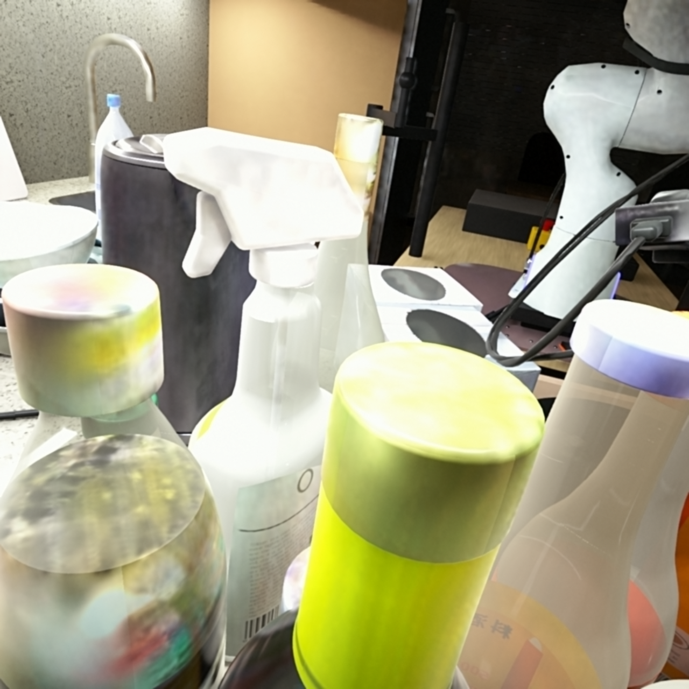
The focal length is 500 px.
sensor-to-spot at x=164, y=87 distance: 160.5 centimetres
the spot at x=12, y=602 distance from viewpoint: 11.7 centimetres
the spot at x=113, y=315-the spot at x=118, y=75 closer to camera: the spot at x=113, y=315
